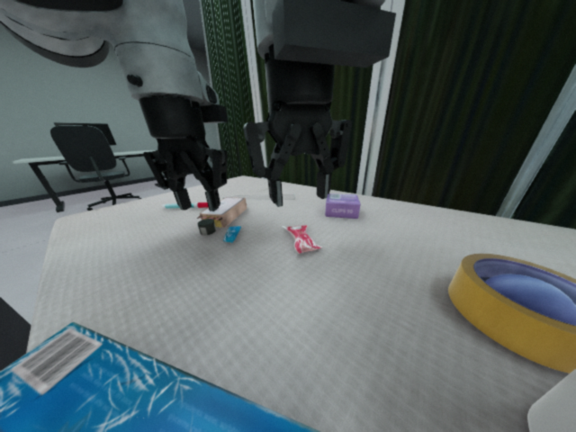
The purple box @ [350, 204] further away than the spot at pixel [166, 8]? (Y/N) Answer: Y
What is the depth value of the spot at pixel [162, 392], in mm? Use a full sentence. Answer: The camera sees the spot at pixel [162, 392] at a depth of 95 mm.
Camera-to-spot at pixel [90, 34] range, in mm? Use a full sentence. Answer: The scene depth at the spot at pixel [90, 34] is 191 mm.
Tell me how far into the scene the spot at pixel [70, 391] sits, measured from the camera. Report lengths in mm. Use a full sentence. Answer: The estimated depth of the spot at pixel [70, 391] from the camera is 97 mm.
Depth of the spot at pixel [339, 52] from the viewer, in mm? Use a full sentence. Answer: The image puts the spot at pixel [339, 52] at a depth of 126 mm.
How far is the spot at pixel [143, 94] from me, looking through this camera, in mm? Use a full sentence. Answer: The distance between the camera and the spot at pixel [143, 94] comes out to 212 mm.
